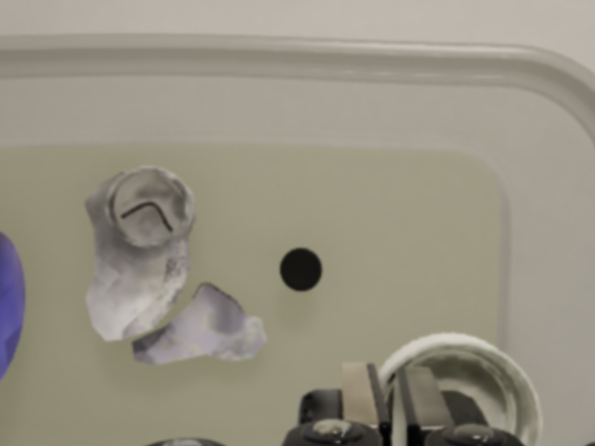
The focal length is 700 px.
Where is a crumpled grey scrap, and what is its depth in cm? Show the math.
Location: (125, 306)
Opposite edges: (139, 167), (142, 333)
Span in the image = sqrt((142 - 139)**2 + (333 - 167)**2) = 166 px
True span ~ 4.0 cm
Distance from the camera = focal length * true span / span in the image = 700 * 4.0 / 166 = 16.9 cm
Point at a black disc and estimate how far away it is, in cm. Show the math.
Location: (301, 275)
Opposite edges: (280, 269), (322, 269)
Span in the image = 322 - 280 = 42 px
True span ~ 1.0 cm
Distance from the camera = focal length * true span / span in the image = 700 * 1.0 / 42 = 16.7 cm
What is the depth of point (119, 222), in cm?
16.9
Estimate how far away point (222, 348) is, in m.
0.178
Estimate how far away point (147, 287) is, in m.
0.171
